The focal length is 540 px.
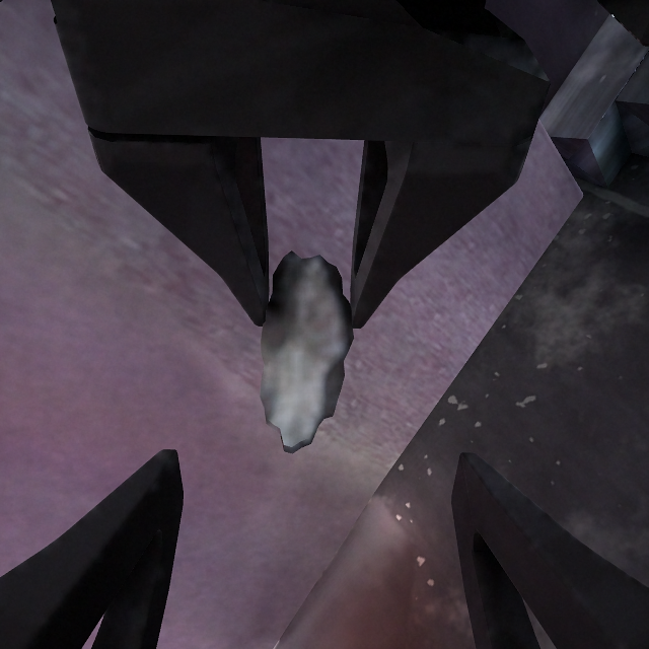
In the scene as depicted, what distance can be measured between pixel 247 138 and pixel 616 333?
29.2 centimetres

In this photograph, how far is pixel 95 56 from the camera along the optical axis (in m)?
0.073

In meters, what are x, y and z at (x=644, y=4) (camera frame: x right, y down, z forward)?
(0.044, -0.044, 0.074)

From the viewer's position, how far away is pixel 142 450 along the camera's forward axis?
0.291 meters

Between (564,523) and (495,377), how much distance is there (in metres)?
0.103

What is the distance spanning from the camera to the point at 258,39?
0.074m

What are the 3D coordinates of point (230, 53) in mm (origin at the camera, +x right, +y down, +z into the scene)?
(-13, -38, 75)

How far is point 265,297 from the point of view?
0.149 metres

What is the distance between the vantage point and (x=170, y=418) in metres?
0.293

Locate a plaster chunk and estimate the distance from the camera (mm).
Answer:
(290, 391), 144 mm

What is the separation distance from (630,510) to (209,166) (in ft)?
1.008

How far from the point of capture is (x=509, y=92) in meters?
0.079

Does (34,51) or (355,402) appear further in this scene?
(355,402)

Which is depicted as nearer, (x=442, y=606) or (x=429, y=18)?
(x=429, y=18)

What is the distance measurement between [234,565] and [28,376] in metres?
0.191

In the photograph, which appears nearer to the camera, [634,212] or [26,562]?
[26,562]

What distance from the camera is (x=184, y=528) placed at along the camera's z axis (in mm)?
325

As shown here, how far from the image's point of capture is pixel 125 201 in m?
0.234
